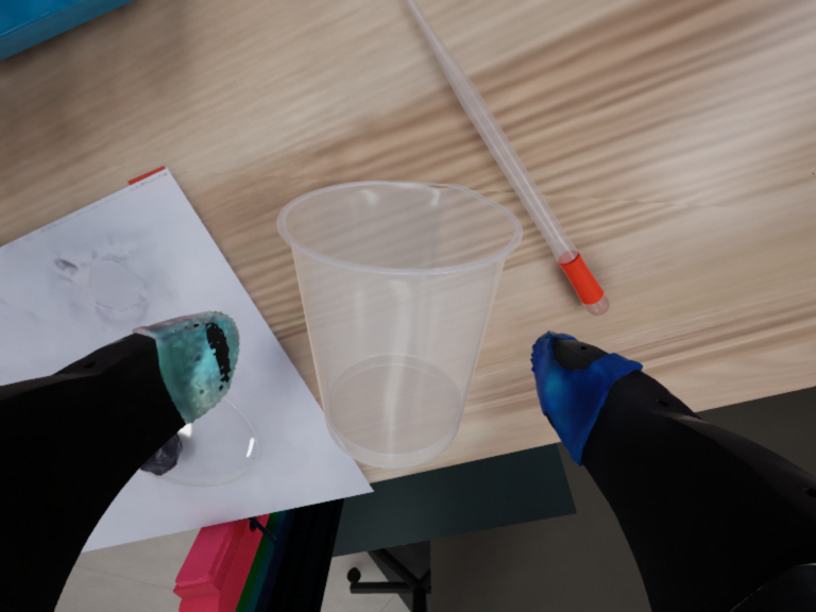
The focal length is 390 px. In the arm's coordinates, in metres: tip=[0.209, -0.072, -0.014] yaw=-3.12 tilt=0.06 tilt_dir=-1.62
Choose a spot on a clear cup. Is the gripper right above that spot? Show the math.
Clear cup: at (418, 258)
Spot straight below the gripper: (399, 257)
Offset right in the image ~ 0.008 m
Offset up in the image ~ 0.000 m
Image right, in the arm's axes = (cos(yaw), sin(yaw)) = (cos(-3.12), sin(-3.12)) = (-1.000, -0.022)
Image up, in the arm's axes = (-sin(yaw), cos(yaw)) = (0.022, -1.000)
Move = offset right * image right + offset up * image up = 0.008 * (-1.000, -0.022) + 0.000 * (0.022, -1.000) = (-0.008, 0.000) m
Goal = tip + move = (0.209, -0.072) + (-0.008, 0.000) = (0.201, -0.072) m
Distance to move = sqrt((-0.008)**2 + 0.000**2) = 0.008 m
Lined up (within 0.02 m)? 0.008 < 0.02, so yes
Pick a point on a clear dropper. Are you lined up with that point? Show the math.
Clear dropper: at (477, 107)
Spot straight below the gripper: (399, 257)
Offset right in the image ~ 0.026 m
Offset up in the image ~ 0.060 m
Image right, in the arm's axes = (cos(yaw), sin(yaw)) = (cos(-3.12), sin(-3.12)) = (-1.000, -0.022)
Image up, in the arm's axes = (-sin(yaw), cos(yaw)) = (0.022, -1.000)
Move = offset right * image right + offset up * image up = 0.026 * (-1.000, -0.022) + 0.060 * (0.022, -1.000) = (-0.025, -0.061) m
Goal = tip + move = (0.209, -0.072) + (-0.025, -0.061) = (0.184, -0.133) m
Distance to move = sqrt((-0.025)**2 + (-0.061)**2) = 0.066 m
Lined up (within 0.02 m)? 0.066 >= 0.02, so no
